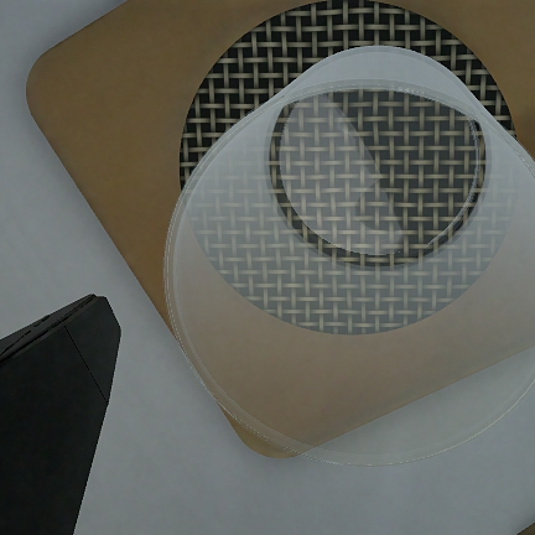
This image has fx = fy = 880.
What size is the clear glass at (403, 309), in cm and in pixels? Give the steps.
Real size ≈ 7.0 cm
Endpoints: (228, 127), (508, 418)
Apparent size = √((508 − 228)² + (418 − 127)²) = 404 px
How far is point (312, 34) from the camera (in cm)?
25.2
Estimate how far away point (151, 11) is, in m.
0.253
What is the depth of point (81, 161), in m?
0.268
